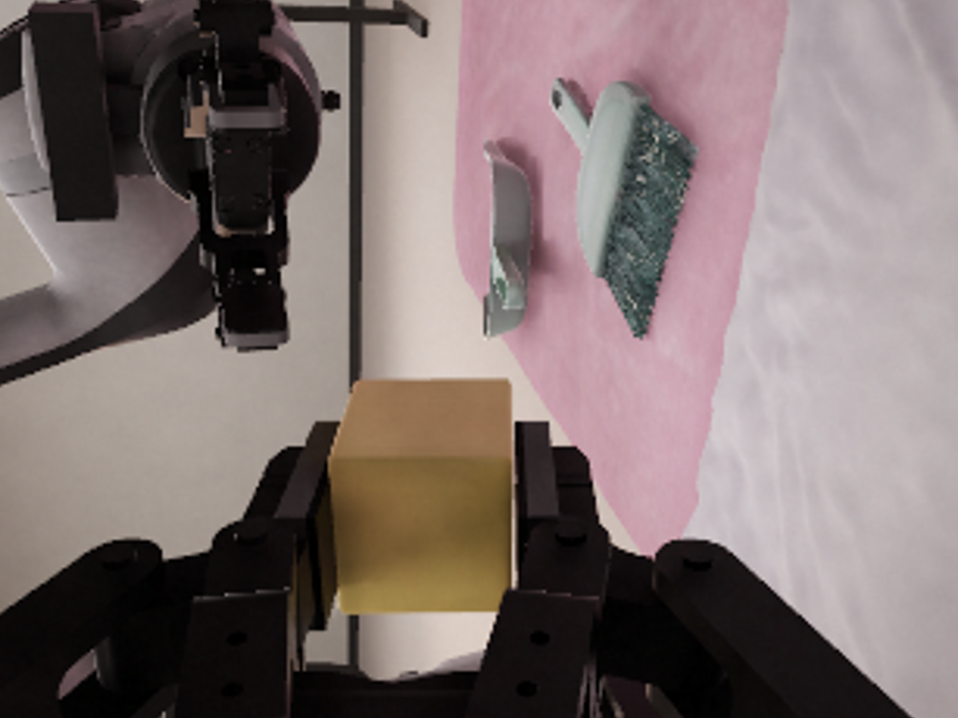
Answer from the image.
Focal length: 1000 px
Width across the yellow block near 425,516, please. -> 31 mm
How far apart are the green brush near 647,148 and the yellow block near 425,516 in real space, point to point? -> 409 mm
What distance is the dustpan near 510,279 from the camera at? -> 677 mm
What is the longest measurement of the yellow block near 425,516? -> 44 mm
